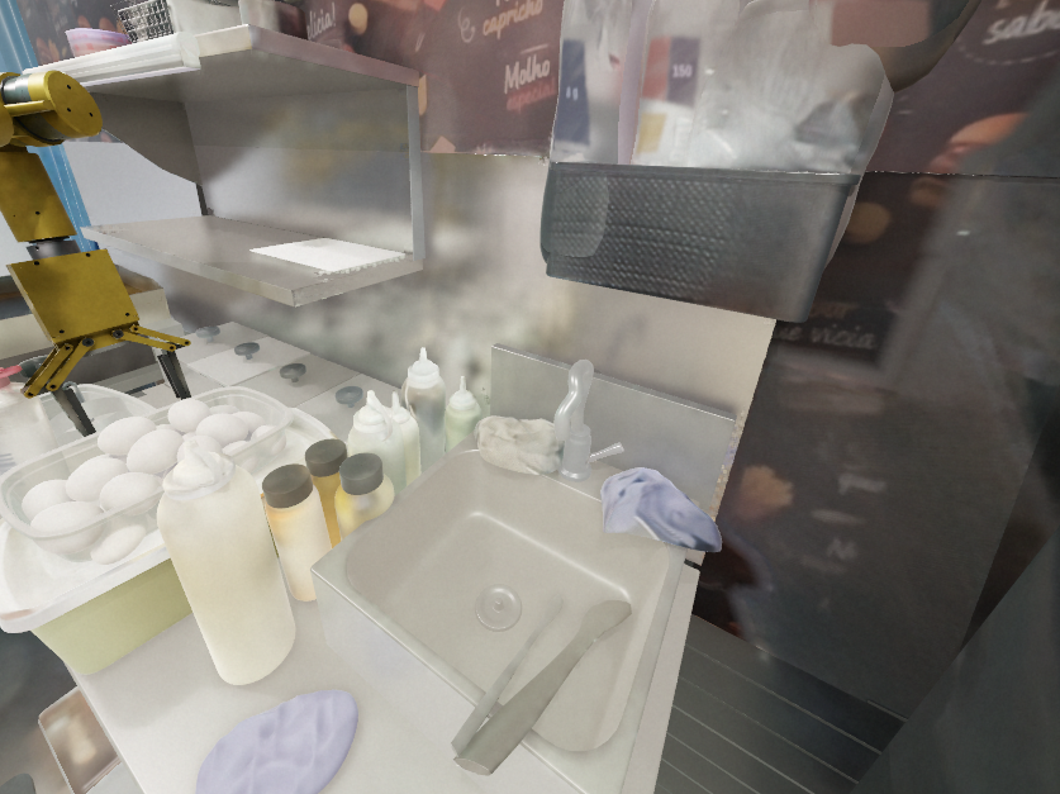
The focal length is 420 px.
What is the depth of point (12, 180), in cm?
44.5
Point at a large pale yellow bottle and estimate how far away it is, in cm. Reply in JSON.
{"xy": [238, 560], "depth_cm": 37.1}
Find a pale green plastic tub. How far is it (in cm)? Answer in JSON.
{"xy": [91, 645], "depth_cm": 41.2}
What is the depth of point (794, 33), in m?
0.275
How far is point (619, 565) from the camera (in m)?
0.512
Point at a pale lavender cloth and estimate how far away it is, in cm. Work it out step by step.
Pixel: (635, 507)
Opposite edges: (657, 539), (668, 480)
Apparent size = √((668 - 657)² + (539 - 480)²) = 60 px
Actual size ≈ 7.0 cm
Distance = focal length × actual size / apparent size = 420 × 7.0 / 60 = 49.0 cm
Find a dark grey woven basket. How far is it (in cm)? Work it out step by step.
Pixel: (765, 258)
Opposite edges: (699, 305), (705, 168)
Apparent size = √((705 - 699)² + (305 - 168)²) = 137 px
Actual size ≈ 10.8 cm
Distance = focal length × actual size / apparent size = 420 × 10.8 / 137 = 33.1 cm
